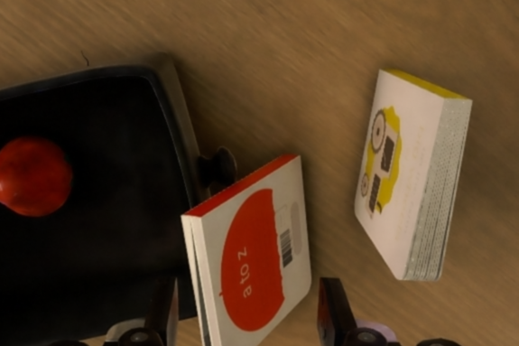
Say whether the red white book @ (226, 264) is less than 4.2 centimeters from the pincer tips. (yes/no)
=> no
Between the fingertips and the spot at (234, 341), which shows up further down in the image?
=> the spot at (234, 341)
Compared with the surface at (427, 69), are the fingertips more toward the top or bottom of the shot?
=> bottom
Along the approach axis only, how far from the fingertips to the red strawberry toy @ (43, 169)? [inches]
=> 4.2 inches
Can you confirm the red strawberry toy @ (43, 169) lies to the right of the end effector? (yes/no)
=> no
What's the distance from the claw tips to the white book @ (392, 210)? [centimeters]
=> 11.4 centimeters
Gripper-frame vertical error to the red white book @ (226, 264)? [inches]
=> down by 0.8 inches
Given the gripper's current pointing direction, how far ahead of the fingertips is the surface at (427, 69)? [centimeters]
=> 15.3 centimeters
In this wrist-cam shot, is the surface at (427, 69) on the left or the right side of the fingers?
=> right
